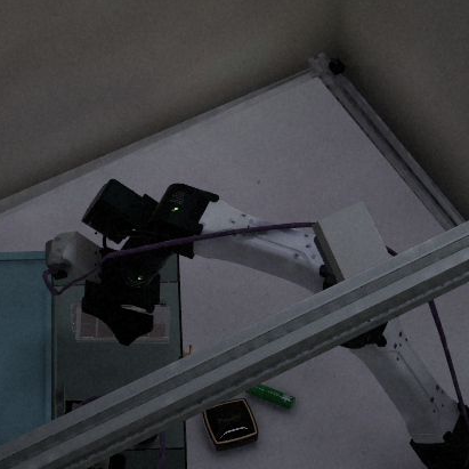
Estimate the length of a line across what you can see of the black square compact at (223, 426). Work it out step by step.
True span ≈ 7.0 cm
Opposite edges: (206, 432), (254, 416)
Apparent span = √((254 − 206)² + (432 − 416)²) = 51 px
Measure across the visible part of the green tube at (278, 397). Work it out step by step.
True span ≈ 4.4 cm
Opposite edges: (264, 392), (294, 404)
Apparent span = √((294 − 264)² + (404 − 392)²) = 32 px
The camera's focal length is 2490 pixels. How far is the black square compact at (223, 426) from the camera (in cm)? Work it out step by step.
Depth = focal length × true span ÷ apparent span = 2490 × 7.0 ÷ 51 = 341.8 cm
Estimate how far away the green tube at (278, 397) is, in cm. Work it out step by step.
Depth = focal length × true span ÷ apparent span = 2490 × 4.4 ÷ 32 = 342.4 cm
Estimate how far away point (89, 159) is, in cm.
376.2
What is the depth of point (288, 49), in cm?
382.9
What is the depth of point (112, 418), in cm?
225.8
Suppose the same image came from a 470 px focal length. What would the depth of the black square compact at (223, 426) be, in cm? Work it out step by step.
Depth = focal length × true span ÷ apparent span = 470 × 7.0 ÷ 51 = 64.5 cm
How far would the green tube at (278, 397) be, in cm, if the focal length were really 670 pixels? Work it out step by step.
Depth = focal length × true span ÷ apparent span = 670 × 4.4 ÷ 32 = 92.1 cm
